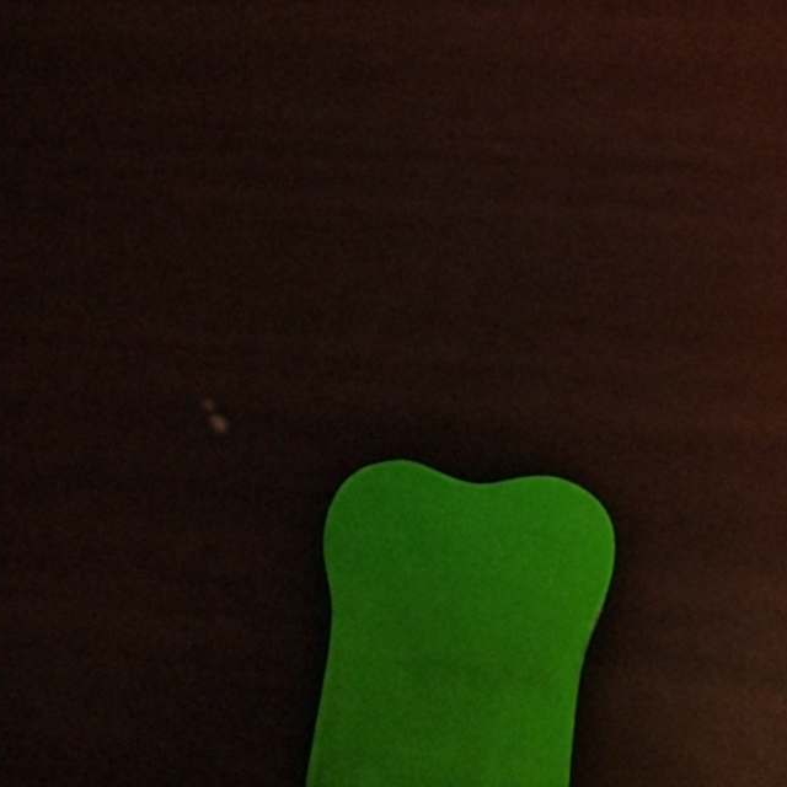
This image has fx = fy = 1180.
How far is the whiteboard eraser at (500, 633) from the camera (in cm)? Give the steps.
Physical span: about 3.4 cm
Edges: (332, 621), (591, 640)
Span in pixels = sqrt((591 - 332)^2 + (640 - 621)^2) = 260 px
Distance from the camera = focal length * physical span / span in pixels = 1180 * 3.4 / 260 = 15.4 cm
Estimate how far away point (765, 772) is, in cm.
16.6
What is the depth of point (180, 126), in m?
0.199
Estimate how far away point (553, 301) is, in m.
0.189
